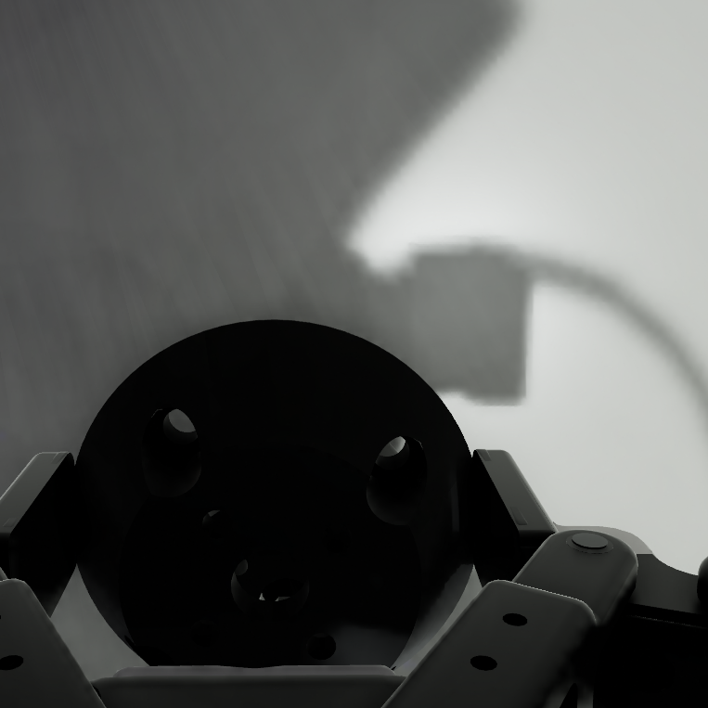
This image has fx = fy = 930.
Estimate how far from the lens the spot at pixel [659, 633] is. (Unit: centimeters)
~12 cm

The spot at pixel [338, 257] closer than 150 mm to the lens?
no

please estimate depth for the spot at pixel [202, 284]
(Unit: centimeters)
~21 cm

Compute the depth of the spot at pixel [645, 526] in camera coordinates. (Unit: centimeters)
~23 cm

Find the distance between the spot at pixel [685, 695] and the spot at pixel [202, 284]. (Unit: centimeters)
~13 cm

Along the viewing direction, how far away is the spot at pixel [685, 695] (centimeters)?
~12 cm

